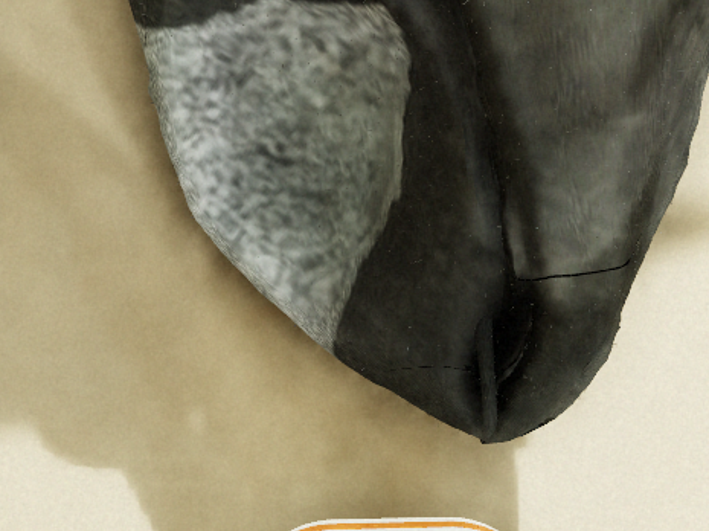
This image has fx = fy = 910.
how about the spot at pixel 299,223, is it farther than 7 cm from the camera Yes
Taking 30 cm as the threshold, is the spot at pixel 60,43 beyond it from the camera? No
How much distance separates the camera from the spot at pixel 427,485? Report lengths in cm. Looks like 16.3 cm.
